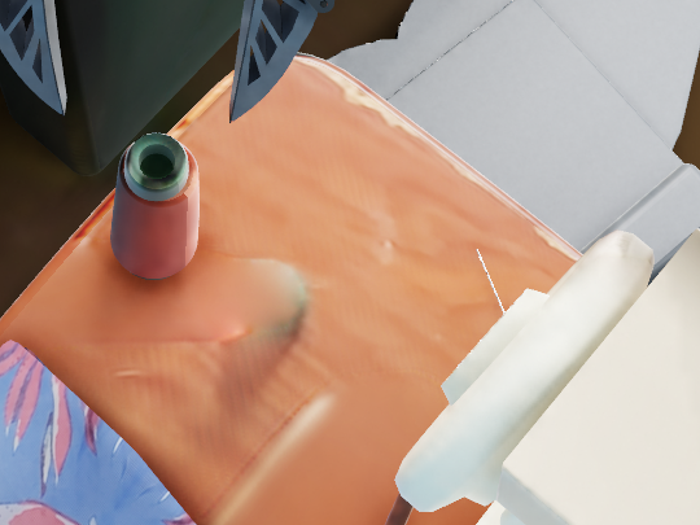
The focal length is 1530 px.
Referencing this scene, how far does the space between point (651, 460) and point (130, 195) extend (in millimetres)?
238

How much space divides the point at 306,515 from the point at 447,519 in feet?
0.20

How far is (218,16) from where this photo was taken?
4.396ft

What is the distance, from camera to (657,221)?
4.299 ft

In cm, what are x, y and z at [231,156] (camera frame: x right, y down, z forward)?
(-5.2, -4.7, 67.3)

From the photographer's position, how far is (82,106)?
1197 millimetres

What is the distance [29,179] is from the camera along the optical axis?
1385 millimetres

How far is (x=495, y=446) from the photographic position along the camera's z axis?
40.9cm

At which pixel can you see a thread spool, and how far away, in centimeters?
[166,206], 55.7 centimeters

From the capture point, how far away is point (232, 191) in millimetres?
669

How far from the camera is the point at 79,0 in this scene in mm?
1019

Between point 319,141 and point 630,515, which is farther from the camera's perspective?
point 319,141

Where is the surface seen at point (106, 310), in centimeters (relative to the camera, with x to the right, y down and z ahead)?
(-10.3, 2.0, 64.9)

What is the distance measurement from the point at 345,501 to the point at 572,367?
25.4cm

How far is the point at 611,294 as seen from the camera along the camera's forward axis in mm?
411

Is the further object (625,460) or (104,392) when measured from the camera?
(104,392)

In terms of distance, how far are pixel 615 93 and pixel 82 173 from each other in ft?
1.62
